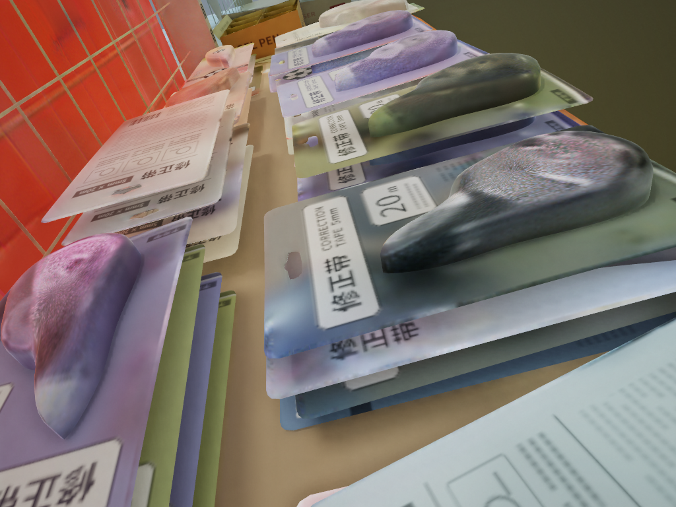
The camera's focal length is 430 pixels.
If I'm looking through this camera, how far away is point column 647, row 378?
roughly 11.5 centimeters
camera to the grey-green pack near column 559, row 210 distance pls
roughly 13.6 centimeters
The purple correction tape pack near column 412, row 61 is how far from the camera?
roughly 31.2 centimeters
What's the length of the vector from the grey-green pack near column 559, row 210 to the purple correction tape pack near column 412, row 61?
roughly 21.6 centimeters
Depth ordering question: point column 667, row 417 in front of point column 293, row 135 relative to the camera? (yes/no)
yes
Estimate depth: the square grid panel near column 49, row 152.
roughly 27.6 centimeters
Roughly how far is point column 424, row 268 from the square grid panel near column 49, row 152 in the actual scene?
roughly 25.9 centimeters
